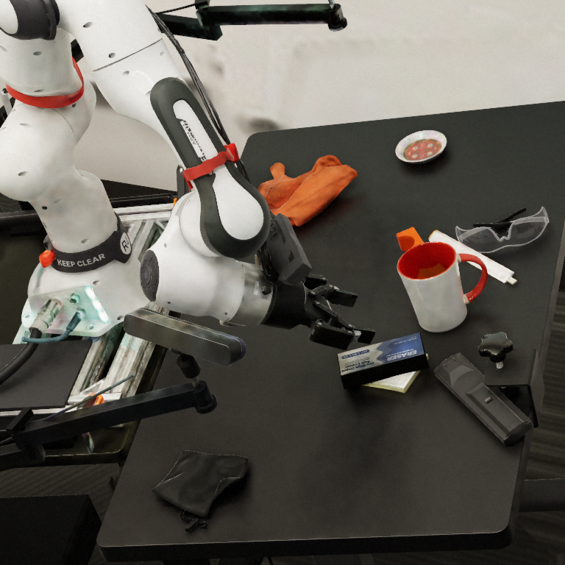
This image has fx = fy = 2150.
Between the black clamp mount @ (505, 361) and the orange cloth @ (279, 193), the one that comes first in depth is the black clamp mount.
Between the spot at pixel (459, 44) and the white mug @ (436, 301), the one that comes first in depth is the white mug @ (436, 301).
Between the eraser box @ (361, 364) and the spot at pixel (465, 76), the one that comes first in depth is the eraser box @ (361, 364).
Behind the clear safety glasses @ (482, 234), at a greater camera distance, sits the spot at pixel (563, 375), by 1.03 m.
